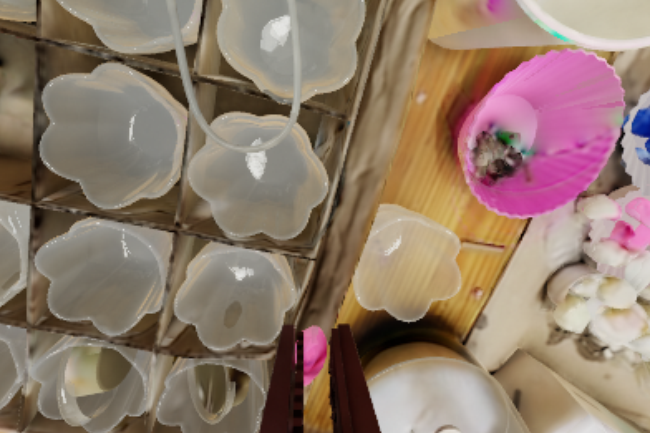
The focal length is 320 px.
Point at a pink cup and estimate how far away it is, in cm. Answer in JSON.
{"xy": [584, 130], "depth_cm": 16.4}
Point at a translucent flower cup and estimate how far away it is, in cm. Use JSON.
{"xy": [231, 302], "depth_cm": 17.9}
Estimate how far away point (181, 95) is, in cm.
16.7
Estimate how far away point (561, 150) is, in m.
0.17
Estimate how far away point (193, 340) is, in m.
0.16
